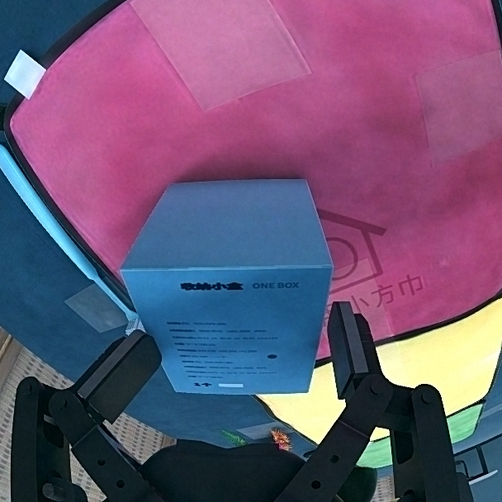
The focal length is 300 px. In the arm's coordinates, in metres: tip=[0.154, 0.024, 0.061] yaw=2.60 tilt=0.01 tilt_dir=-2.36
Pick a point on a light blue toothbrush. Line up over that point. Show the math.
Light blue toothbrush: at (7, 160)
Going straight down, the gripper lands at: (243, 246)
Offset right in the picture ≈ -0.145 m
Offset up in the picture ≈ 0.069 m
Picture right, in the arm's axes = (cos(yaw), sin(yaw)) = (cos(2.60), sin(2.60)) = (-0.857, 0.516)
Picture up, in the arm's axes = (-sin(yaw), cos(yaw)) = (-0.516, -0.857)
Move = offset right * picture right + offset up * picture up = -0.145 * (-0.857, 0.516) + 0.069 * (-0.516, -0.857) = (0.089, -0.134) m
Goal = tip + move = (0.154, 0.024) + (0.089, -0.134) = (0.243, -0.110) m
Distance to move = sqrt(0.089^2 + (-0.134)^2) = 0.161 m
Lined up before moving (within 0.02 m)? 0.161 >= 0.02, so no
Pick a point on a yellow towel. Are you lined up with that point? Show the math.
Yellow towel: at (454, 364)
Going straight down, the gripper lands at: (243, 246)
Offset right in the picture ≈ 0.221 m
Offset up in the picture ≈ -0.154 m
Picture right, in the arm's axes = (cos(yaw), sin(yaw)) = (cos(2.60), sin(2.60)) = (-0.857, 0.516)
Picture up, in the arm's axes = (-sin(yaw), cos(yaw)) = (-0.516, -0.857)
Move = offset right * picture right + offset up * picture up = 0.221 * (-0.857, 0.516) + (-0.154) * (-0.516, -0.857) = (-0.110, 0.246) m
Goal = tip + move = (0.154, 0.024) + (-0.110, 0.246) = (0.044, 0.270) m
Distance to move = sqrt((-0.110)^2 + 0.246^2) = 0.269 m
Lined up (within 0.02 m)? 0.269 >= 0.02, so no
